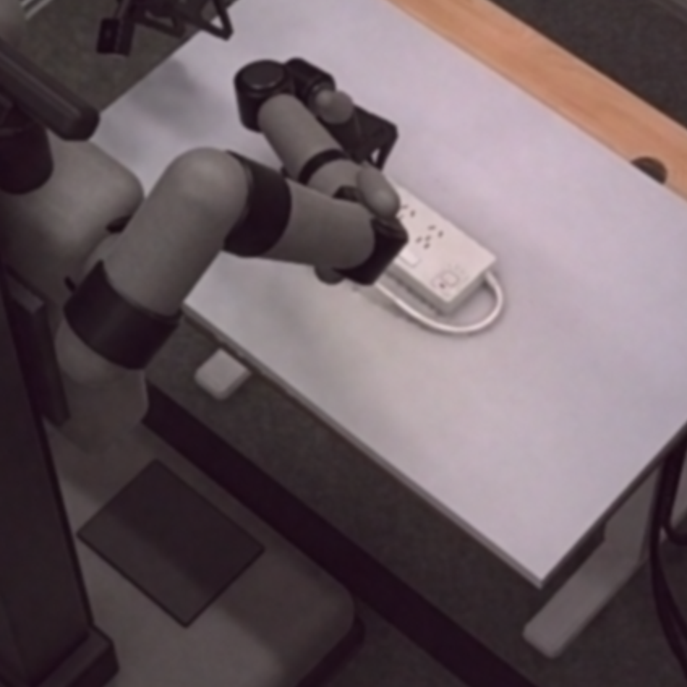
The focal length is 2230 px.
> For this image, determine the depth of the spot at 253,7. Answer in a sentence.
Its depth is about 2.8m.
> What is the depth value of the spot at 195,80? Tell me briefly.
Approximately 2.7m.
> How far off is the spot at 112,588 from whoever took this picture? Tell me briefly.
Estimated at 2.8m.
> Can you see whether the spot at 488,621 or the spot at 2,448 is farther from the camera? Answer in a sentence.
The more distant is the spot at 488,621.
